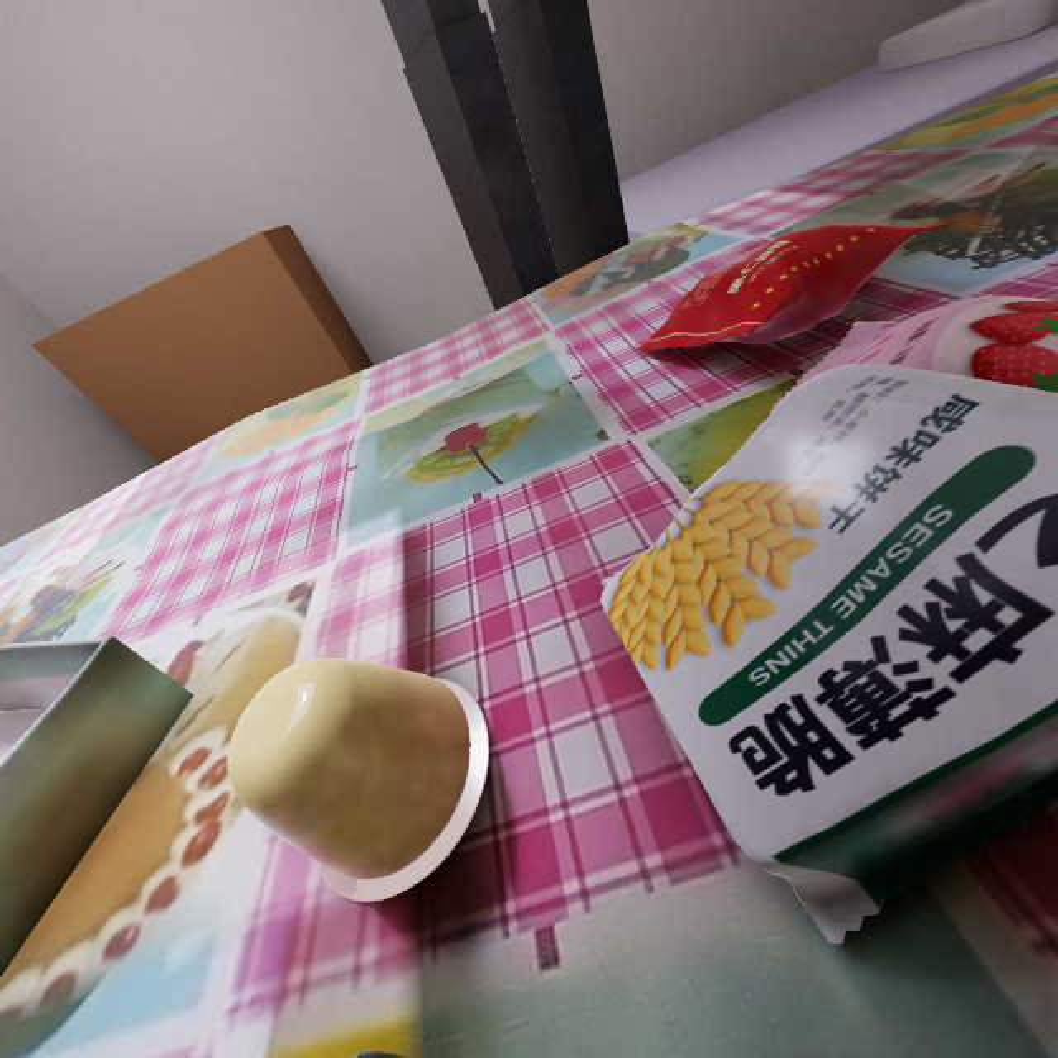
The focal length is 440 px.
[request] More than 0.098 meters wide: is that true of the yellow jelly cup? Write 1 for yes and 0 for no.
[reply] 0
[request] Which of the white cracker pack at [875, 592] and the red snack pack at [762, 281] is the camera farther from?
[reply] The red snack pack.
[request] What depth does the camera see the yellow jelly cup at in metres?
[reply] About 0.076 meters.
